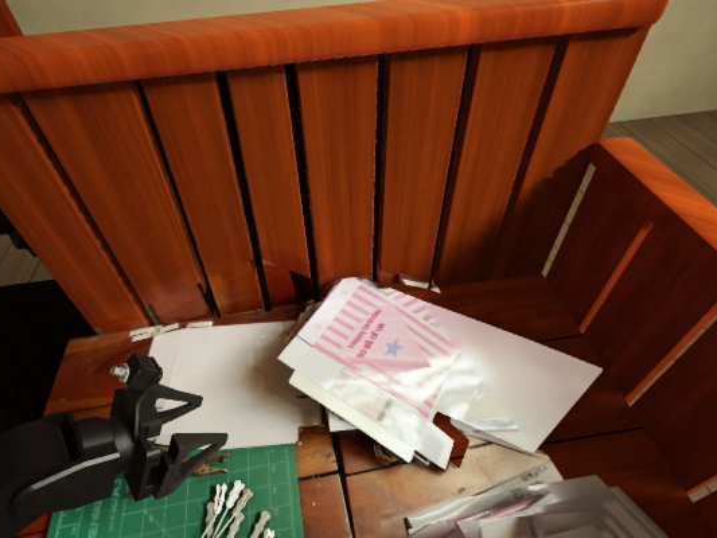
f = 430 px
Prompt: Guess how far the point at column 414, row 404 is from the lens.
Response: Somewhere near 575 mm.

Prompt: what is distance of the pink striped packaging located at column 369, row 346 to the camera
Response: I'd estimate 620 mm.

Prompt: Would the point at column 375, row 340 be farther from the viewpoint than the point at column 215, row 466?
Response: yes

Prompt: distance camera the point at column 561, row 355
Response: 636 mm or so.

